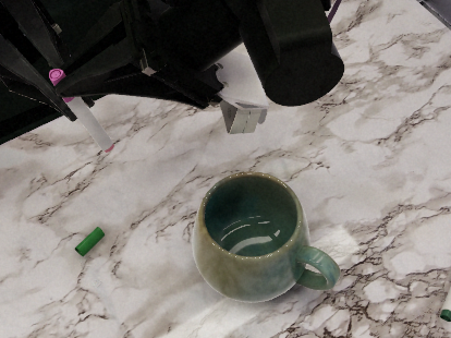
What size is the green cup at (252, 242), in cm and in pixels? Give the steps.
True size ≈ 11.6 cm
Endpoints: (217, 182), (283, 293)
Size in pixels = sqrt((283 - 217)^2 + (293 - 182)^2) = 129 px
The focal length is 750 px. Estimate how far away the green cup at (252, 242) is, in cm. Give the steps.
Distance from the camera = focal length * true size / size in pixels = 750 * 11.6 / 129 = 67.4 cm
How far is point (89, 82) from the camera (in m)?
0.60
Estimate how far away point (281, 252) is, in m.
0.65
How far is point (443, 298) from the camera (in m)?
0.71
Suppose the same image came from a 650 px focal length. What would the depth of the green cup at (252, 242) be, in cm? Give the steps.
Distance from the camera = focal length * true size / size in pixels = 650 * 11.6 / 129 = 58.4 cm
